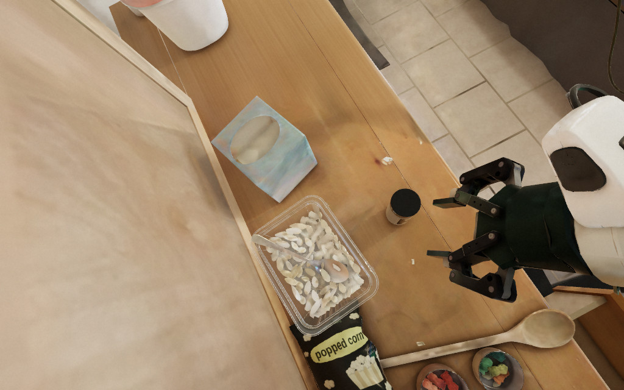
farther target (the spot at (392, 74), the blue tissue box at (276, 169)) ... The spot at (392, 74).
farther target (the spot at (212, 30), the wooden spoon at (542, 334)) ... The spot at (212, 30).
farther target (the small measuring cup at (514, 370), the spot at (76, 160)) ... The small measuring cup at (514, 370).
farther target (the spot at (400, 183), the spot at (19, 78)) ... The spot at (400, 183).
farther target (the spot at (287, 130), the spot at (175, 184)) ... The spot at (287, 130).
